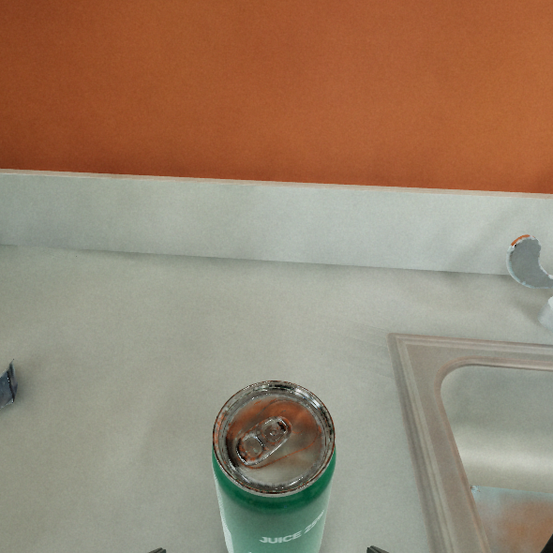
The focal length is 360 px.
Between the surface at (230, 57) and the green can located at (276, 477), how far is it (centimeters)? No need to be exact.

38 centimeters

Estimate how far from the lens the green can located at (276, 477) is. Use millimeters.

144 millimeters

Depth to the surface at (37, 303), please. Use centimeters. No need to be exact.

40 centimeters

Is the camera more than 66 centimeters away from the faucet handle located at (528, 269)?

no

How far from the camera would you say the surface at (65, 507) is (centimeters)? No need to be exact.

23 centimeters

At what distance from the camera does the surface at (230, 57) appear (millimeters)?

363 millimeters

